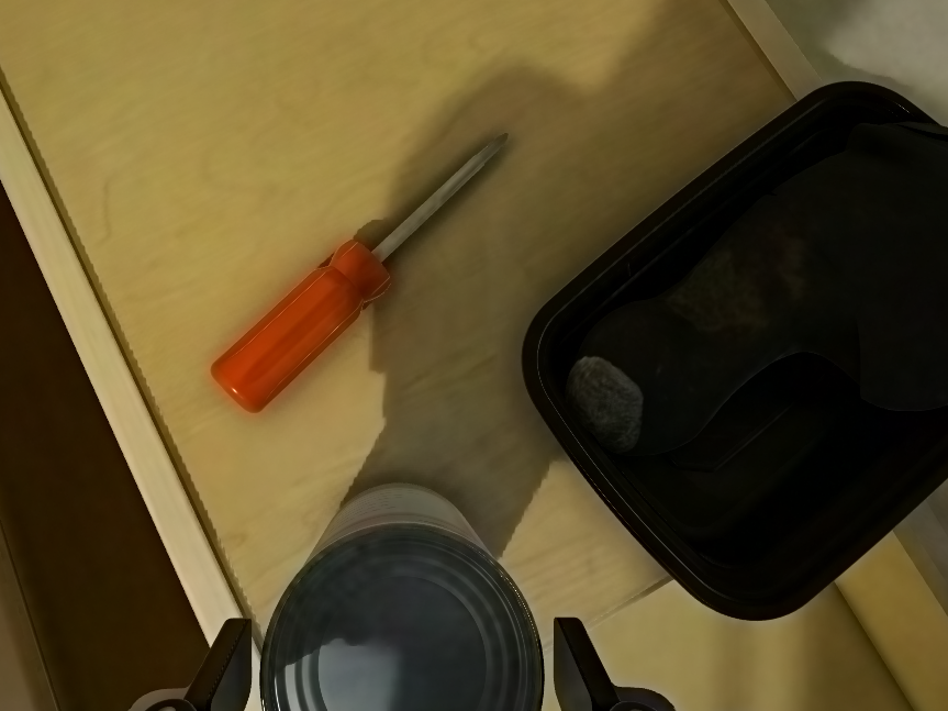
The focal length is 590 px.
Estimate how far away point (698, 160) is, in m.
0.303
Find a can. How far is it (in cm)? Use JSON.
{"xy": [366, 676], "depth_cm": 15.9}
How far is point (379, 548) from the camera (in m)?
0.164
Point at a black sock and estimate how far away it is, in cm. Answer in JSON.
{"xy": [789, 277], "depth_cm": 22.7}
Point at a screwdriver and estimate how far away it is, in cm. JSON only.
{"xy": [333, 312], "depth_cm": 25.6}
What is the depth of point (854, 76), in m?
0.393
